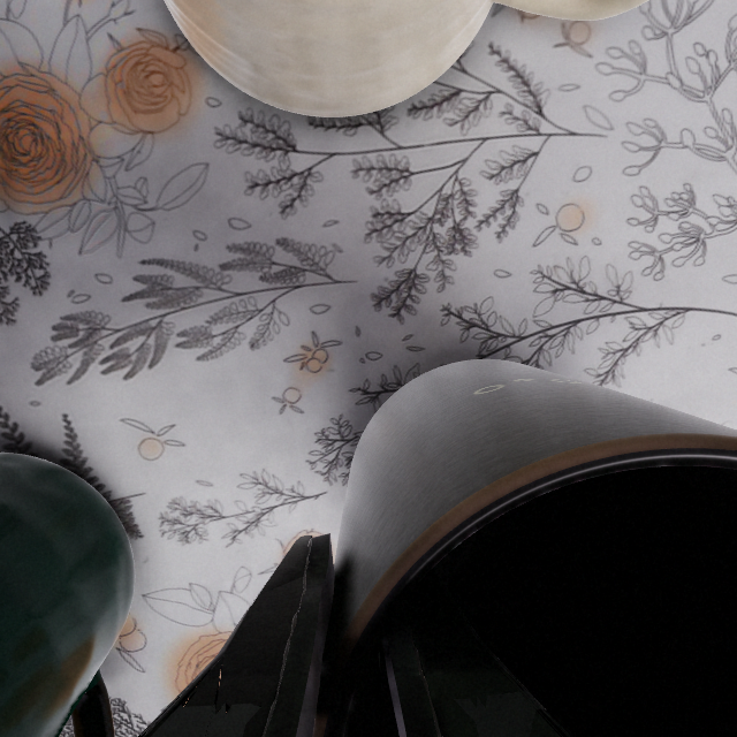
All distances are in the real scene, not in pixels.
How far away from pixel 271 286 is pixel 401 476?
0.112 m

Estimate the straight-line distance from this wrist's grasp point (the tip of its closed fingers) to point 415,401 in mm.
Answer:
47

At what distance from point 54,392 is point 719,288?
8.80 inches

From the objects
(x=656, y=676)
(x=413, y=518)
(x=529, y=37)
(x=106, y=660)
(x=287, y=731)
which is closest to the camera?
(x=287, y=731)

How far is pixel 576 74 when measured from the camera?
0.174 meters

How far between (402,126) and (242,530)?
0.476 ft

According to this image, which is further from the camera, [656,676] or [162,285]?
[162,285]

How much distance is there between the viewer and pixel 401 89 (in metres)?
0.157

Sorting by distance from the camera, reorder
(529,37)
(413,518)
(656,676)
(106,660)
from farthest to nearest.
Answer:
(106,660) > (529,37) > (656,676) > (413,518)

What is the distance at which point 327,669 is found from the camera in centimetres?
6.5

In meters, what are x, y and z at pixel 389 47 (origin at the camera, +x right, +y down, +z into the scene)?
(0.005, -0.074, 0.129)

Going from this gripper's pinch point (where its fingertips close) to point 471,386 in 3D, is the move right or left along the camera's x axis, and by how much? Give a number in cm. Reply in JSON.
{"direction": "right", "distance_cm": 2.4}

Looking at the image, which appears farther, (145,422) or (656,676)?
(145,422)

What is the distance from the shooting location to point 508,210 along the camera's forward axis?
0.180 m

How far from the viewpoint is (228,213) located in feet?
0.586

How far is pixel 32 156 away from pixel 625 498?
0.674 feet

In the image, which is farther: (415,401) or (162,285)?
(162,285)

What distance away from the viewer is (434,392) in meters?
0.129

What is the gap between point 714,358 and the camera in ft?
0.621

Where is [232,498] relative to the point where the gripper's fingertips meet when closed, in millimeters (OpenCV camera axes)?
(-45, 13, 100)

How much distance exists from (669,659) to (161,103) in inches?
7.94

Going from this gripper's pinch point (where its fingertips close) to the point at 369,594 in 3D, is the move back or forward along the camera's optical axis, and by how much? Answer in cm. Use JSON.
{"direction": "back", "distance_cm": 3.2}

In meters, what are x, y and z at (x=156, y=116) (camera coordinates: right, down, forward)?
(-0.066, -0.078, 0.174)

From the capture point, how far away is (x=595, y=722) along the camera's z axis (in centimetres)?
12.3

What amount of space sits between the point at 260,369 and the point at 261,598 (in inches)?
4.77

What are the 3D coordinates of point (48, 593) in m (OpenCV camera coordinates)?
(-0.081, 0.057, 0.141)

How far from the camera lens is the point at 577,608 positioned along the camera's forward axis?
0.523 feet
